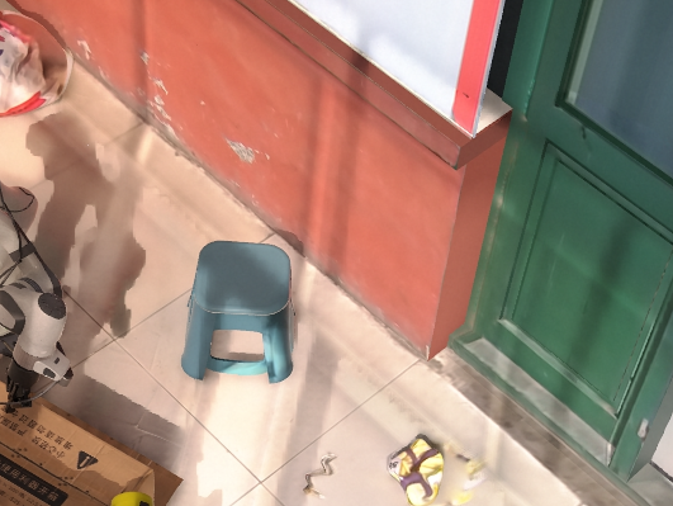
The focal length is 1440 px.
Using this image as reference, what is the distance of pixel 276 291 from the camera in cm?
378.2

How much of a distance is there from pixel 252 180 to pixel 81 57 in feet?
2.71

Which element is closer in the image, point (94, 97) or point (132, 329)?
point (132, 329)

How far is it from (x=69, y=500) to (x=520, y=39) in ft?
4.85

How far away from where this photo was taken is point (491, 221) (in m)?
3.69

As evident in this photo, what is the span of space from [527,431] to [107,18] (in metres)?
1.76

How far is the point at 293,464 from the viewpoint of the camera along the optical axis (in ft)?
12.34

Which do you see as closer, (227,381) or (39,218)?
(227,381)

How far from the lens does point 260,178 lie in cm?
416.7

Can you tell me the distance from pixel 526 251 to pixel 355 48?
0.68 meters

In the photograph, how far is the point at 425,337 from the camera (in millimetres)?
3949

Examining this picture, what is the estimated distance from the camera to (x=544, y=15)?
10.306ft

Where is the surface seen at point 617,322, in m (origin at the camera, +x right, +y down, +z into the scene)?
(0.688, 0.171, 3.528)

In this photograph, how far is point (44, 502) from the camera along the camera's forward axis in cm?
332.6

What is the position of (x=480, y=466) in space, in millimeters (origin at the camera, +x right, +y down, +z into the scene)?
(382, 563, 3805)

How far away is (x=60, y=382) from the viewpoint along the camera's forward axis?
3.36 meters

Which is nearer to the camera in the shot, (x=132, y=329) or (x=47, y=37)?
(x=132, y=329)
